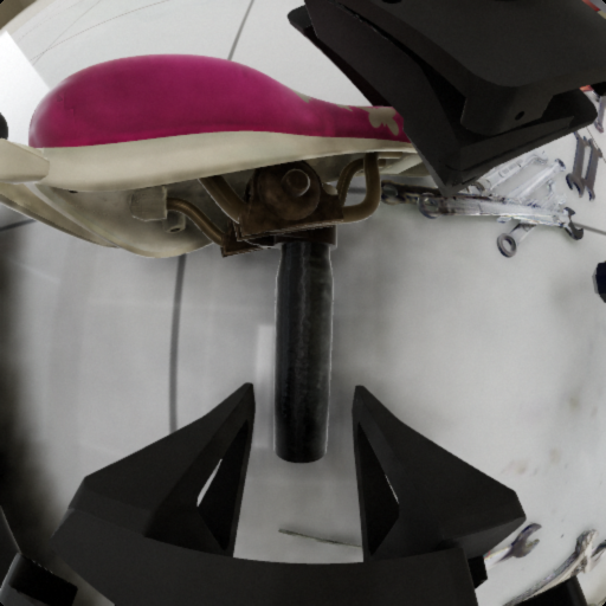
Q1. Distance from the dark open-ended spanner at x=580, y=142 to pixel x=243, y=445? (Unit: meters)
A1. 0.394 meters

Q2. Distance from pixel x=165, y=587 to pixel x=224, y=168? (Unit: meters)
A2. 0.073 meters

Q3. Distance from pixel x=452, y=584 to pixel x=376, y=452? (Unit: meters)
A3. 0.048 meters

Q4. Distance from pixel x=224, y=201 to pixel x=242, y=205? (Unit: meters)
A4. 0.005 meters

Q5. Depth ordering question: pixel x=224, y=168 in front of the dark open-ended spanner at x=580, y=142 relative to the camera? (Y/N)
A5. Y

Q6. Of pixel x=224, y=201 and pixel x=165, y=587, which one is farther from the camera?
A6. Pixel x=224, y=201

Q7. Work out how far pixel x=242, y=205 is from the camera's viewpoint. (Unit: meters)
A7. 0.079 meters

